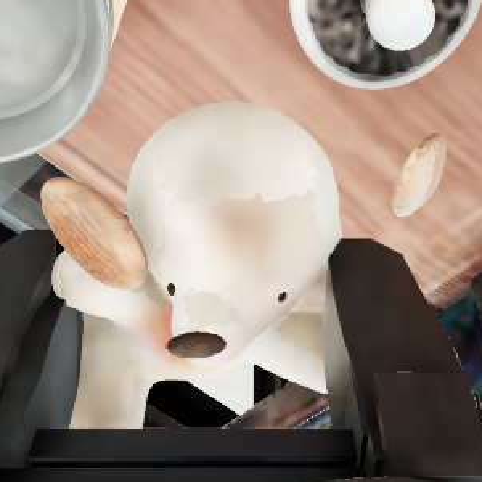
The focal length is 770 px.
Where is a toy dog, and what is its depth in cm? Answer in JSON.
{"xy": [233, 217], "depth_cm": 11.8}
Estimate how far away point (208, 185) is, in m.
0.119
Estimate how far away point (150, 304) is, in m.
0.135
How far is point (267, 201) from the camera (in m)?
0.119
